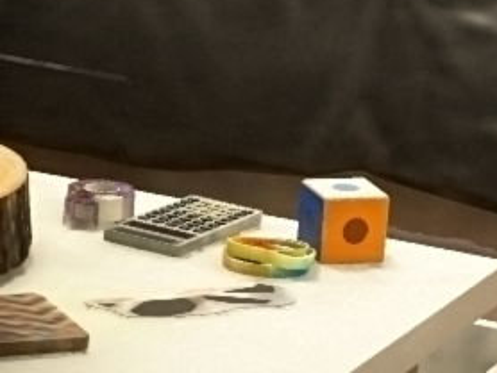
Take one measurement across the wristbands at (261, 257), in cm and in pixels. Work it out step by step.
True span ≈ 7.3 cm
Edge pixels: (221, 257), (314, 257)
Span in pixels = 314 − 221 = 93 px
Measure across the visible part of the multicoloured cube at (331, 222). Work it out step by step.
True span ≈ 7.5 cm
Edge pixels: (299, 222), (387, 222)
Span in pixels = 387 − 299 = 88 px
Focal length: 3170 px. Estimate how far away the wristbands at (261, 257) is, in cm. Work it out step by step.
Distance = focal length × true span ÷ span in pixels = 3170 × 7.3 ÷ 93 = 248.8 cm
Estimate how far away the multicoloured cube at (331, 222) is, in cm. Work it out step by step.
Distance = focal length × true span ÷ span in pixels = 3170 × 7.5 ÷ 88 = 270.2 cm
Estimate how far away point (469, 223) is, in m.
3.883
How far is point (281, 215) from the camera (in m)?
3.955
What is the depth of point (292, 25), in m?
3.871
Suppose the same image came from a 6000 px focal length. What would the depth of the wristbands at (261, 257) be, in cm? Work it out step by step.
Distance = focal length × true span ÷ span in pixels = 6000 × 7.3 ÷ 93 = 471.0 cm
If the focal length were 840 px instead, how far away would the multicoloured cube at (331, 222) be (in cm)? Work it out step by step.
Distance = focal length × true span ÷ span in pixels = 840 × 7.5 ÷ 88 = 71.6 cm
